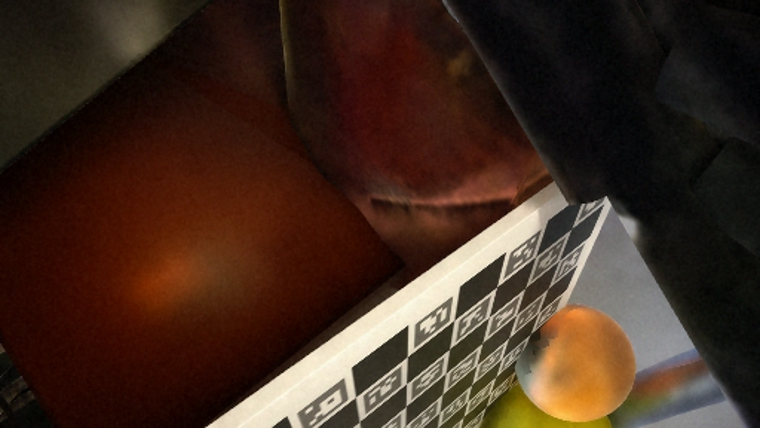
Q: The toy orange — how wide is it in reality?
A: I'd put it at 5.7 cm.
